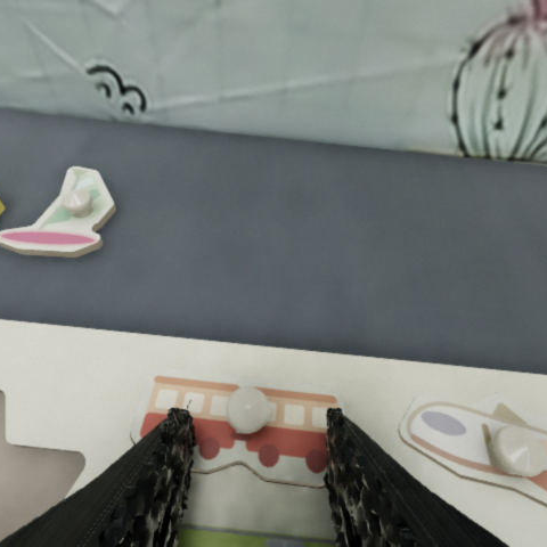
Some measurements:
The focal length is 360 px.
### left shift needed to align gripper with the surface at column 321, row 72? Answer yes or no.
No.

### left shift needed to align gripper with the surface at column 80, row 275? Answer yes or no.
Yes.

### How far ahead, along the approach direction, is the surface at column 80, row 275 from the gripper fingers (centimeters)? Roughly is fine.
6

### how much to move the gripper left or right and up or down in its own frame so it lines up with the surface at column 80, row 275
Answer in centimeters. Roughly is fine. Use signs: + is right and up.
-7, 2

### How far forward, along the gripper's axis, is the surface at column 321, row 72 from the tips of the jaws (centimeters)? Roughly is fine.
13

